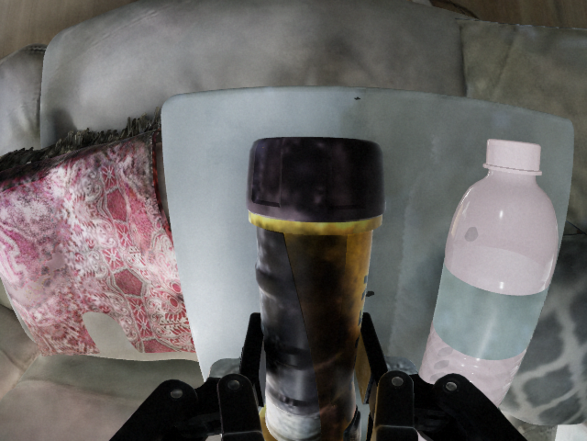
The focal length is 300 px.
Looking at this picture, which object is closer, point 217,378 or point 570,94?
point 217,378

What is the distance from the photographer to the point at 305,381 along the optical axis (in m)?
0.107

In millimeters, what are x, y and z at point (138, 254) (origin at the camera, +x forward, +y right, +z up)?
(373, -213, -47)

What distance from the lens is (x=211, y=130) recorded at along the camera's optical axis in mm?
141

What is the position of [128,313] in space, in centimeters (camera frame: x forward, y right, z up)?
(41.8, -26.4, -14.9)

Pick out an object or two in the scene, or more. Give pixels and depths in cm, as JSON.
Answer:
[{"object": "clear plastic bottle", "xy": [485, 231], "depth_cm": 11.0}]

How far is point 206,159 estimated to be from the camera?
5.70 inches

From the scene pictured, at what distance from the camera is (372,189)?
9.1cm

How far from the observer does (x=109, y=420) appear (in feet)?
1.129

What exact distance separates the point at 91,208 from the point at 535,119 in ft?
1.595

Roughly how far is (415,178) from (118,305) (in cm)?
46.1

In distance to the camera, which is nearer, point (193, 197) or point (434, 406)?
point (434, 406)

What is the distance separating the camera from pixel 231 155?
14.5 cm

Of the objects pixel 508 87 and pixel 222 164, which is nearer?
pixel 222 164

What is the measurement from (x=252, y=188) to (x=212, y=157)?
5.8 cm

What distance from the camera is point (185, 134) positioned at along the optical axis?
14.1 centimetres

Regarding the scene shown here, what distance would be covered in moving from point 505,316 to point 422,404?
61mm

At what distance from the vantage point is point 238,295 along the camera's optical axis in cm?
16.6
